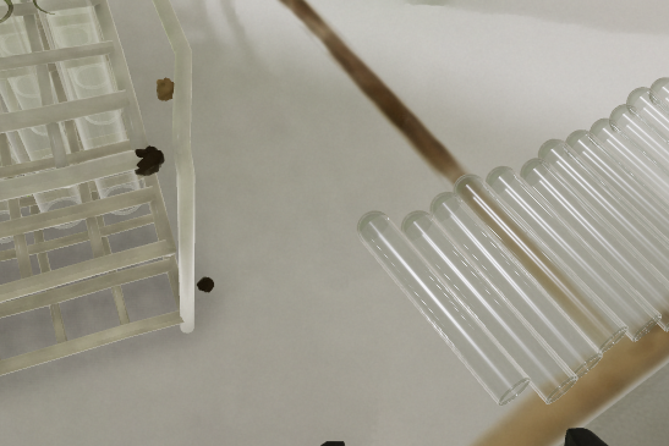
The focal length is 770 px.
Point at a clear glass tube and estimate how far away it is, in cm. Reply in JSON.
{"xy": [383, 244], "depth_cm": 22.8}
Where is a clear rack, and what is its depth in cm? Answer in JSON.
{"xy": [76, 172], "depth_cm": 15.1}
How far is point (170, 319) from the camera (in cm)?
20.8
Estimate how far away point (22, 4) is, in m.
0.175
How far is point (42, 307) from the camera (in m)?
0.207
